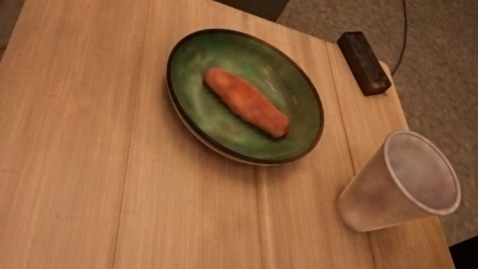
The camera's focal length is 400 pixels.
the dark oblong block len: 127 millimeters.
